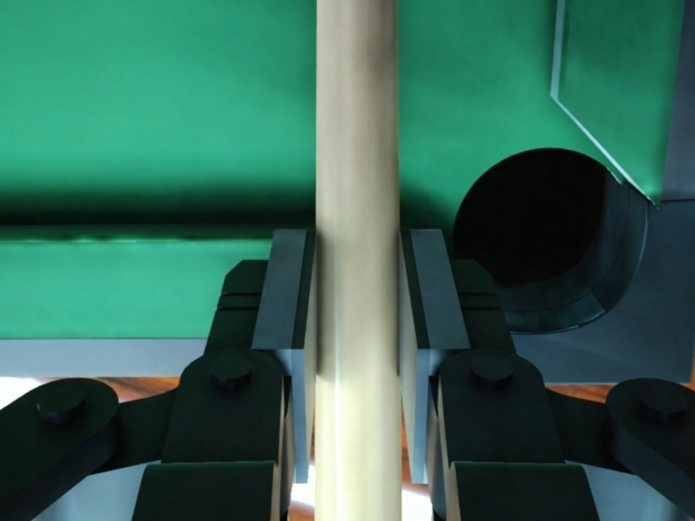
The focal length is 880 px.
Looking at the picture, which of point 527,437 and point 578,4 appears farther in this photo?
point 578,4

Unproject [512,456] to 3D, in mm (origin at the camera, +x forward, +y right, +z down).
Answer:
(91, 17, 20)

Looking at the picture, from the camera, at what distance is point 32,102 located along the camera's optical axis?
0.175 m

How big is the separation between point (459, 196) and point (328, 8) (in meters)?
0.061

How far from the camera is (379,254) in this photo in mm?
136

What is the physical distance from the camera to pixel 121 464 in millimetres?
97

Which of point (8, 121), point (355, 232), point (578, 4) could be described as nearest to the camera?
point (355, 232)

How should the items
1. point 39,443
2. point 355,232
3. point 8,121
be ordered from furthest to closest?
1. point 8,121
2. point 355,232
3. point 39,443

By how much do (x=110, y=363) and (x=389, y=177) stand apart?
0.251ft

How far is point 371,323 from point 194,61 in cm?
6.9

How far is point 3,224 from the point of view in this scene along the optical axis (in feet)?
0.601

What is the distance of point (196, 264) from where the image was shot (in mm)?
171

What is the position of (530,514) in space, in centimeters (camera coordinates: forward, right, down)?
(7.7, 1.6, 2.2)

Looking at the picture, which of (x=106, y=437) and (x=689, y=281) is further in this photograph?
(x=689, y=281)

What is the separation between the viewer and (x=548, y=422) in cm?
9.6

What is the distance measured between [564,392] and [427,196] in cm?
10.8

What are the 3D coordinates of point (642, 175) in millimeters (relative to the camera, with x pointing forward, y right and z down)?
(163, 54, -16)

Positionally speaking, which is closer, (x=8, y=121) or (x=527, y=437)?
(x=527, y=437)

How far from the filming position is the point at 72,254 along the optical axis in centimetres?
17.1

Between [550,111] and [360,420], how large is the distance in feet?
0.248

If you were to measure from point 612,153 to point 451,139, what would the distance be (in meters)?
0.032

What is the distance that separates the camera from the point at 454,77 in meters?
0.173

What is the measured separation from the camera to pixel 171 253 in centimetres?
17.1
